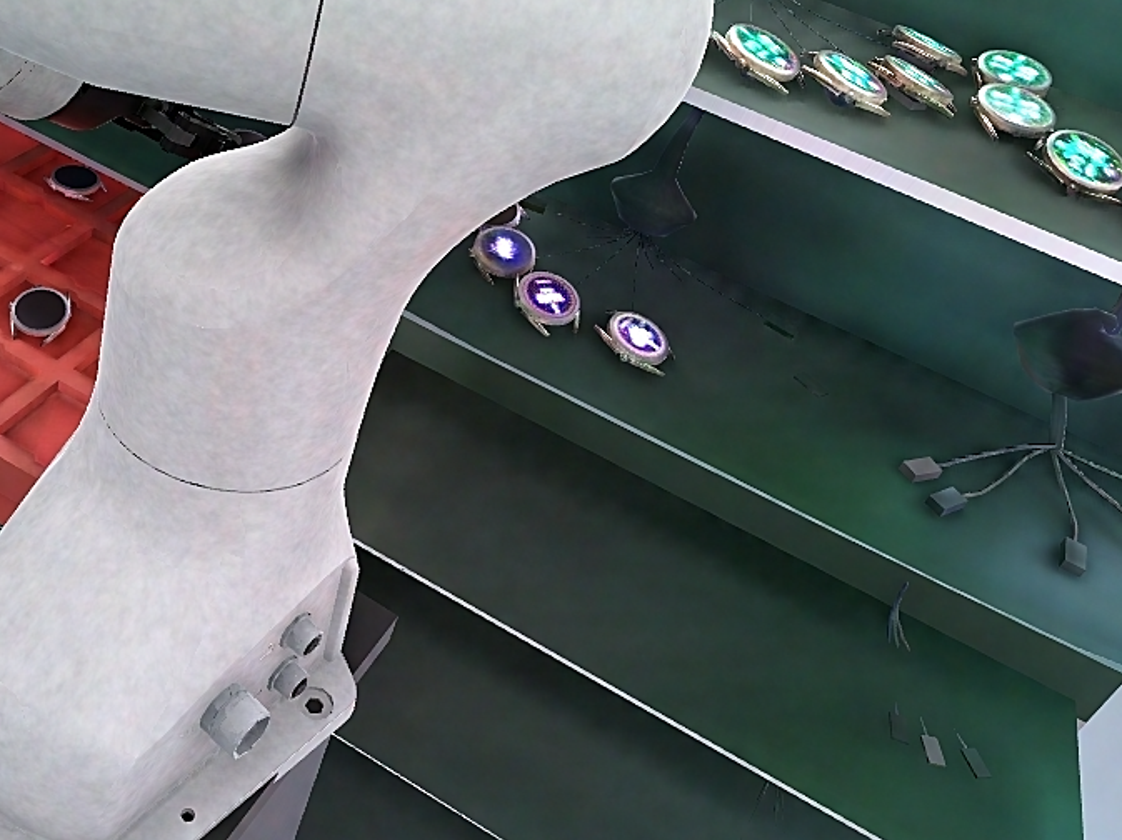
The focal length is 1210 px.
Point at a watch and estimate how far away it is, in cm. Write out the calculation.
Location: (1019, 110)
Edges: (975, 113), (1050, 107)
Apparent size = √((1050 - 975)² + (113 - 107)²) = 75 px
Real size ≈ 4.7 cm
Depth = focal length · real size / apparent size = 1210 · 4.7 / 75 = 75.8 cm
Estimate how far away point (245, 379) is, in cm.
42.9
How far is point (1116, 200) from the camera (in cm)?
66.7
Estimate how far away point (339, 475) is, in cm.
49.9
